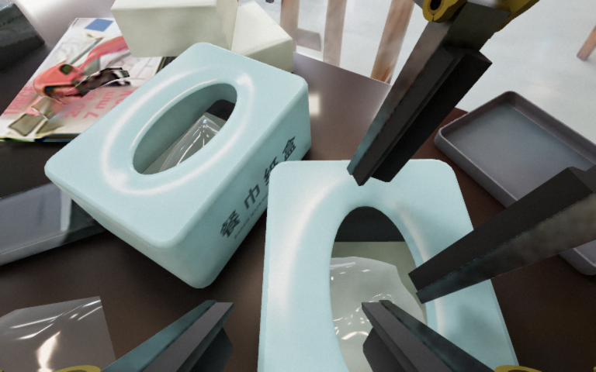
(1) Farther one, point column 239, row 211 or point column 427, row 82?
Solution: Point column 239, row 211.
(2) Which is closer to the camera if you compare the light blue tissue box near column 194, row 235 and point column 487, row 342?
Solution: Point column 487, row 342.
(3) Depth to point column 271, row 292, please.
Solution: Around 13.9cm.
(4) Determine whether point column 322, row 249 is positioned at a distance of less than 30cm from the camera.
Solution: Yep.
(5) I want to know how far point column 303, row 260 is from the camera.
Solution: Around 14.7cm.
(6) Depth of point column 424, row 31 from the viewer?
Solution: Around 10.1cm.
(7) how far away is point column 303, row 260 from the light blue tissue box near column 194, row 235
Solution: Around 6.3cm.
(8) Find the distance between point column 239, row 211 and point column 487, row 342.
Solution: Around 14.9cm.
